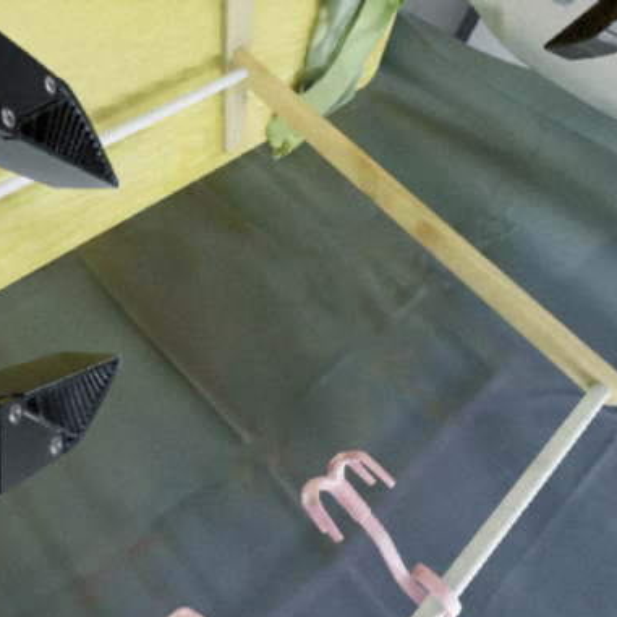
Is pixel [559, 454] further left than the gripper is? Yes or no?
No
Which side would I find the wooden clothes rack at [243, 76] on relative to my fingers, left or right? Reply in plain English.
Relative to the gripper, the wooden clothes rack at [243, 76] is on the right.
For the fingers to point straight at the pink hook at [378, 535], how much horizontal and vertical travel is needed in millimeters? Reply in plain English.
The horizontal and vertical correction to target the pink hook at [378, 535] is 133 millimeters right and 168 millimeters down.
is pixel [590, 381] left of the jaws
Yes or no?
No
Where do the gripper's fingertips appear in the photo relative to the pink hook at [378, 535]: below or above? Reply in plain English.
In the photo, the gripper's fingertips are above the pink hook at [378, 535].
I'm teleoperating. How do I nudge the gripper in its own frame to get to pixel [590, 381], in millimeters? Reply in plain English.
In the gripper's frame, the offset from the fingertips to pixel [590, 381] is 311 millimeters right, 84 millimeters down and 201 millimeters forward.
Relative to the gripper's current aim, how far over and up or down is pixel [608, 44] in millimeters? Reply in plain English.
You point straight at pixel [608, 44] after moving 283 millimeters right and 152 millimeters up.
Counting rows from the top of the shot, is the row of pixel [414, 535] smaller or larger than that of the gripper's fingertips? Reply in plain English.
The row number is larger for pixel [414, 535].
